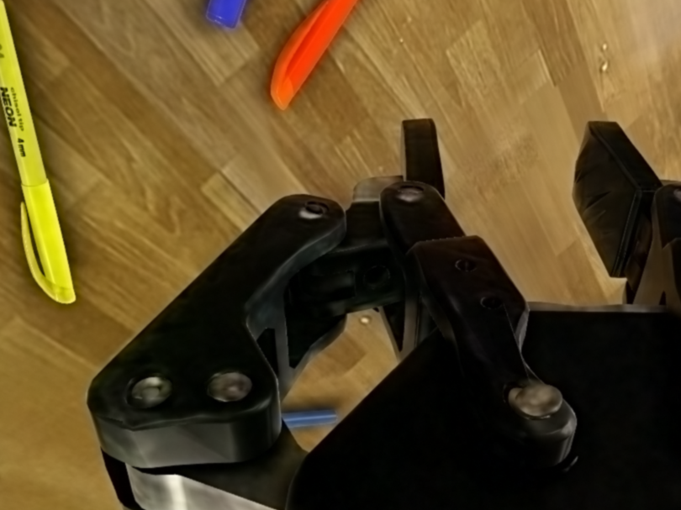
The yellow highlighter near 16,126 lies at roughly 27.3 cm from the camera.
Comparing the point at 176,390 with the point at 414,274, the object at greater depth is the point at 414,274.
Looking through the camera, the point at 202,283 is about 10.0 cm away.
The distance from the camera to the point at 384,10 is 33.3 cm.
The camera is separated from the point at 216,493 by 8.2 cm.
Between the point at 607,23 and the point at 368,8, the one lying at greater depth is the point at 607,23.
